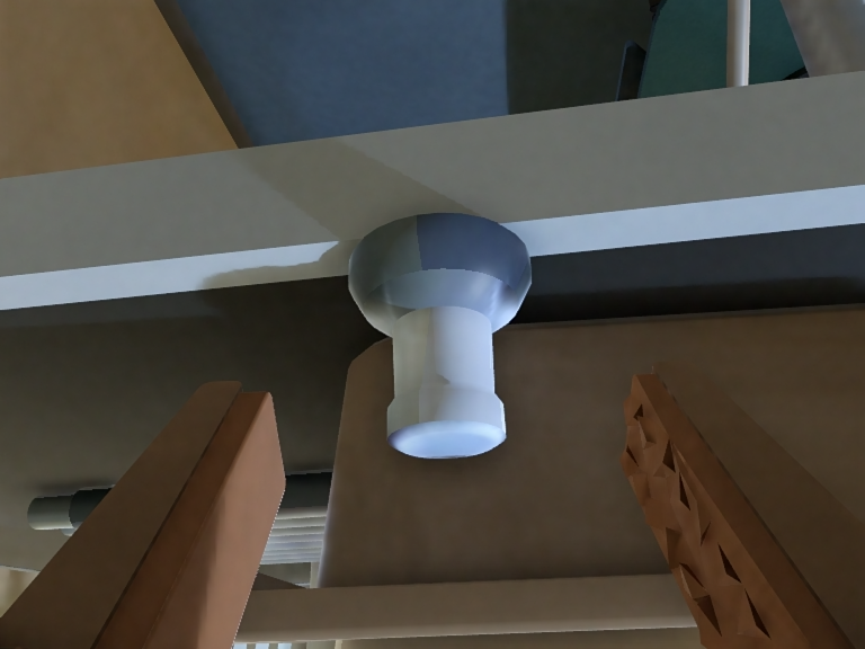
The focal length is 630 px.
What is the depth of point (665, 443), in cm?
5.6
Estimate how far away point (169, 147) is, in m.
0.826
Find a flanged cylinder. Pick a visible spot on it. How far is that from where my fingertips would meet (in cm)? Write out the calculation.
Where the fingertips would meet: pixel (448, 430), depth ≈ 6.8 cm
Flanged cylinder: pixel (447, 340), depth ≈ 10.2 cm
Ahead = object depth - fingertip depth = 10.2 - 6.8 = 3.4 cm
Right of the fingertips ≈ 0.1 cm
Down from the fingertips ≈ -0.9 cm
Straight-line distance = √(ahead² + right² + down²) = √(3.4² + 0.1² + (-0.9)²) = 3.5 cm
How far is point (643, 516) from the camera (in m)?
0.111
